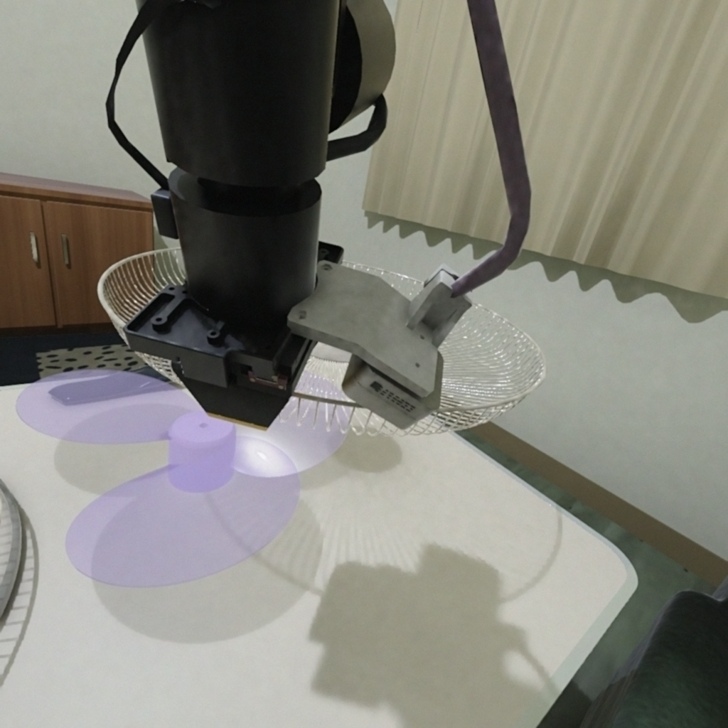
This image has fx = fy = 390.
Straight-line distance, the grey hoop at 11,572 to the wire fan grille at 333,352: 31.7 centimeters.
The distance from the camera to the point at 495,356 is 161.7 centimeters.
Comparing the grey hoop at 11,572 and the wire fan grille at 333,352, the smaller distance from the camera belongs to the grey hoop.
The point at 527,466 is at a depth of 156.7 centimeters.
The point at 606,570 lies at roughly 42.7 centimeters from the camera.
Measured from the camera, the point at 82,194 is 161.2 centimeters away.
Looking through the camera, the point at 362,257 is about 212.8 centimeters away.
